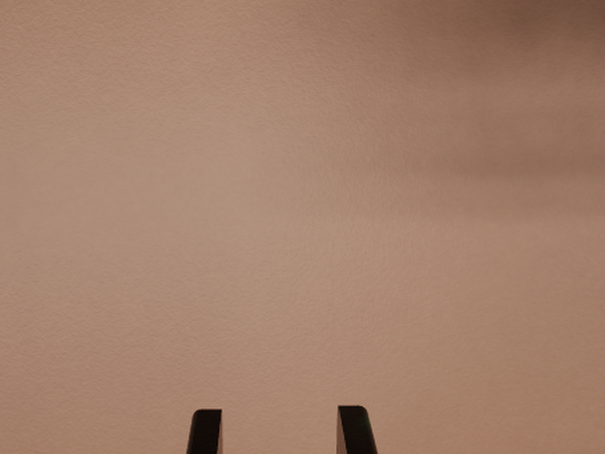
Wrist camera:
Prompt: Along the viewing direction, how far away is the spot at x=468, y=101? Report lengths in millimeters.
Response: 509

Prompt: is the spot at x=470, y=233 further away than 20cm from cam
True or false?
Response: true

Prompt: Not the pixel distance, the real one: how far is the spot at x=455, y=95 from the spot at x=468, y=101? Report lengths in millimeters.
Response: 8

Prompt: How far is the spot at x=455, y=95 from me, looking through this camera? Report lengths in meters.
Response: 0.508

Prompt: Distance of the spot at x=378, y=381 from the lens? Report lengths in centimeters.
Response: 54.4

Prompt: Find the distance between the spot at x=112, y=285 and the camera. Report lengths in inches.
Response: 20.8

